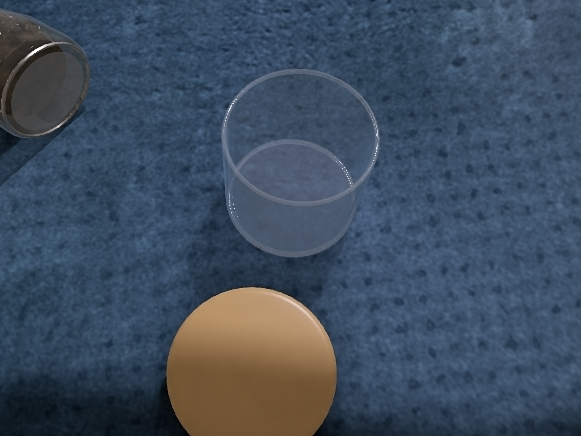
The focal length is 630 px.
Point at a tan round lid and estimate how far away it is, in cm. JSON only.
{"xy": [213, 364], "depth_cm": 14.4}
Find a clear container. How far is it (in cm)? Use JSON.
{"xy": [278, 129], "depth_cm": 17.8}
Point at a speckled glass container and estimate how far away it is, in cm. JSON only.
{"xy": [10, 49], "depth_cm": 16.1}
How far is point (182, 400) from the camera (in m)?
0.14
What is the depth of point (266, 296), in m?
0.15
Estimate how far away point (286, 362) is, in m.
0.14
